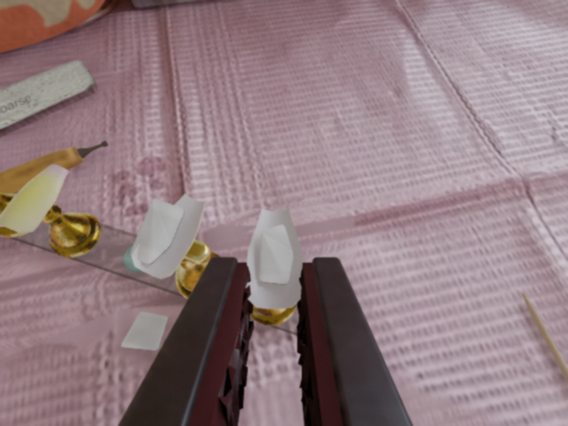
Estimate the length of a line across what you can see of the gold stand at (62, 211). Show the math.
Physical size ~ 2.5 cm
Endpoints: (19, 190), (101, 231)
Size in pixels = sqrt((101 - 19)**2 + (231 - 190)**2) = 92 px
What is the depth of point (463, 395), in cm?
9.4
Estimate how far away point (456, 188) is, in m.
0.12
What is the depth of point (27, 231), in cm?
8.6
